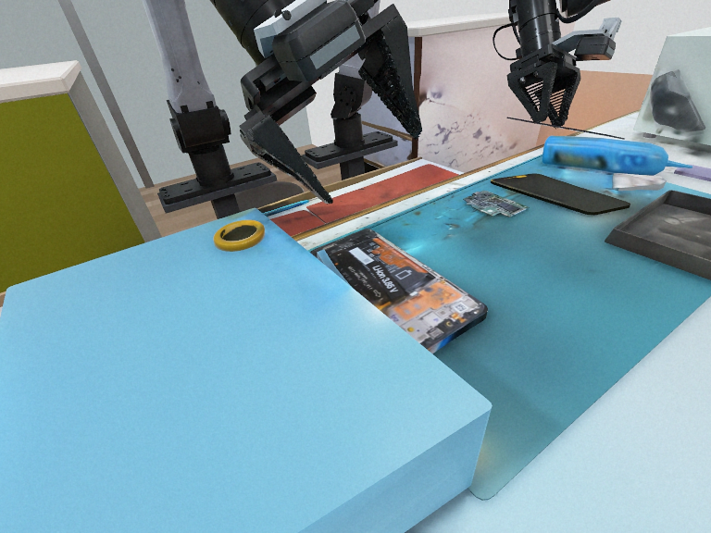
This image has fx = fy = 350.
Question: nearer the camera? the yellow tape roll at (246, 230) or the small circuit board at (507, 207)
Answer in a sentence.
Answer: Weighing the yellow tape roll at (246, 230) against the small circuit board at (507, 207) for camera distance, the nearer is the yellow tape roll.

Question: Looking at this photo, what's the depth of the crumpled cloth at (657, 184)? Answer in a sentence.
Answer: Along the camera's viewing axis, the crumpled cloth at (657, 184) is 40.4 centimeters out.

Question: Estimate the distance from the camera to the dark tray at (662, 228). Answer in a sentence.
Answer: The camera sees the dark tray at (662, 228) at a depth of 34.0 centimeters.

